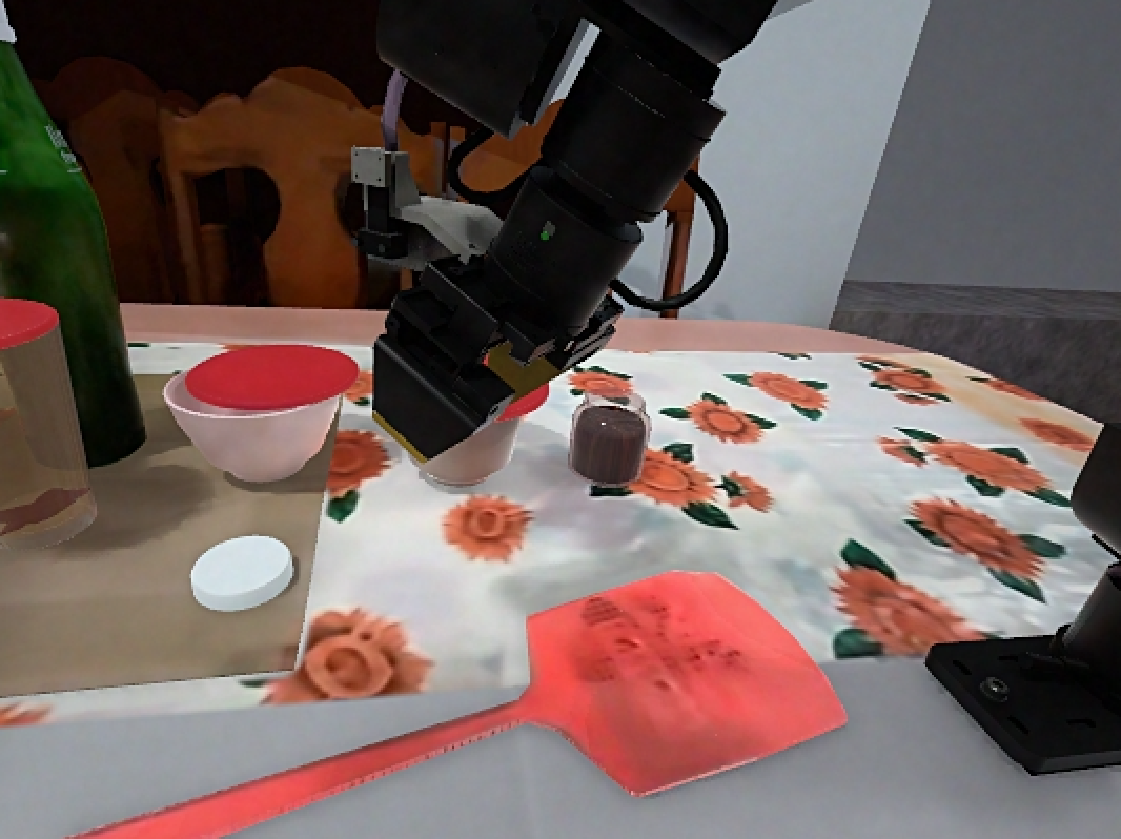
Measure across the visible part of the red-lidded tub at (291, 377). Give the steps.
True size: about 12.5 cm
Edges: (185, 377), (359, 377)
Apparent size = 359 - 185 = 174 px
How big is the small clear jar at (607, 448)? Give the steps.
True size: about 8.9 cm
Edges: (603, 487), (616, 387)
Apparent size = sqrt((616 - 603)^2 + (487 - 387)^2) = 101 px
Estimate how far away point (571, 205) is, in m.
0.24
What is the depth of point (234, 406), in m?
0.41
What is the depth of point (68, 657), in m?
0.31
